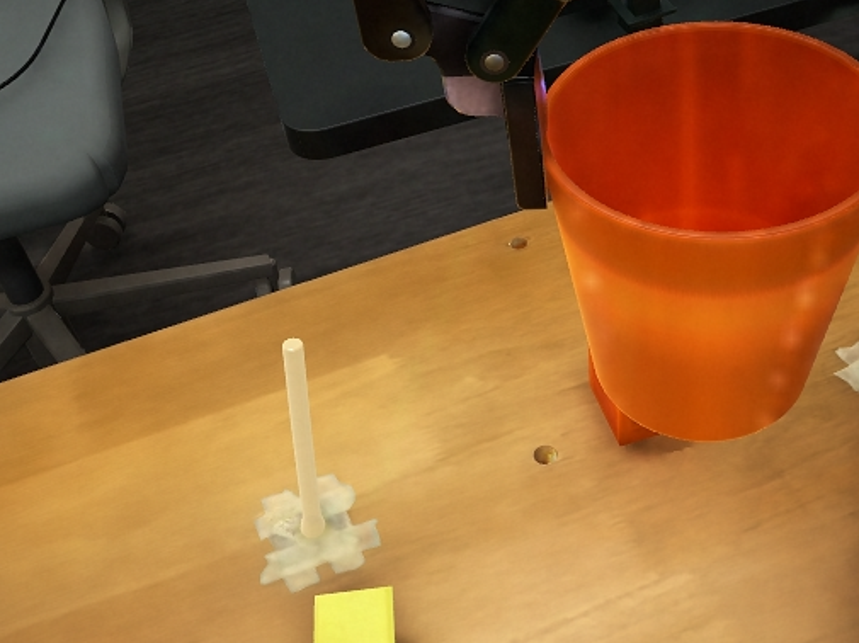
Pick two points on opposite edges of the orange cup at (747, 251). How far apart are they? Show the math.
Actual span ~ 9.8 cm
Edge pixels: (689, 22), (788, 409)
Apparent span = sqrt((788 - 689)**2 + (409 - 22)**2) = 399 px
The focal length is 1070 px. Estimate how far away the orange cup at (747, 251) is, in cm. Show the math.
Depth = focal length * actual span / apparent span = 1070 * 9.8 / 399 = 26.3 cm
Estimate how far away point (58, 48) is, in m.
1.196
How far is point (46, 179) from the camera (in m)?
1.055
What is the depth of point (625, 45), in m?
0.260
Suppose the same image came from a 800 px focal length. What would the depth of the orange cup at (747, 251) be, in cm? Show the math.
Depth = focal length * actual span / apparent span = 800 * 9.8 / 399 = 19.6 cm
